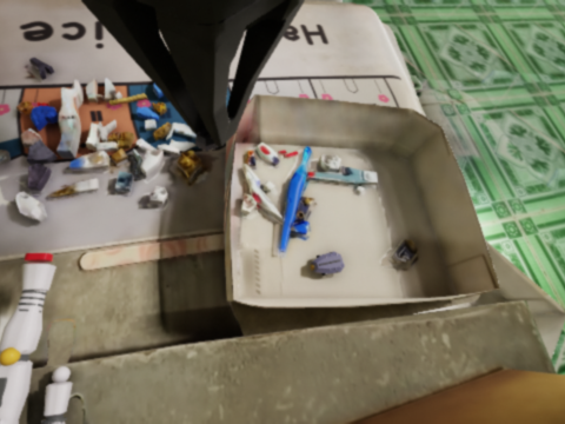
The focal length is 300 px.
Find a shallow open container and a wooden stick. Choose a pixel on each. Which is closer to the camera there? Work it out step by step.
Shallow open container: at (406, 192), depth ≈ 30.0 cm
Wooden stick: at (132, 253), depth ≈ 23.9 cm
Comparison: 23.9 < 30.0
Closer to the camera: wooden stick
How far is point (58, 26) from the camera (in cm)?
31.2
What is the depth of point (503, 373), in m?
0.213
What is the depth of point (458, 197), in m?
0.263
